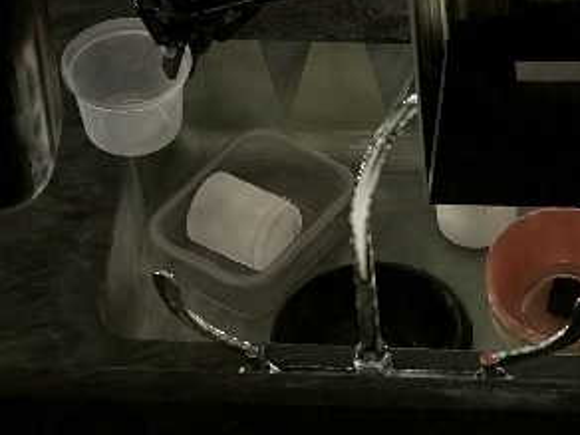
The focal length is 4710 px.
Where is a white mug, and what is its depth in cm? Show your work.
Location: (259, 241)
Opposite edges: (228, 255), (258, 189)
Size in pixels = sqrt((258 - 228)**2 + (255 - 189)**2) = 72 px
Real size ~ 6.8 cm
Distance = focal length * real size / size in pixels = 4710 * 6.8 / 72 = 444.8 cm
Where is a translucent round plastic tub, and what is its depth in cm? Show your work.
Location: (126, 98)
Opposite edges: (111, 152), (134, 18)
Size in pixels = sqrt((134 - 111)**2 + (152 - 18)**2) = 136 px
Real size ~ 12.5 cm
Distance = focal length * real size / size in pixels = 4710 * 12.5 / 136 = 432.9 cm
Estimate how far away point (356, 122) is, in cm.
448.5
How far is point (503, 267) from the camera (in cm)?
431.0
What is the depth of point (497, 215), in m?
4.392
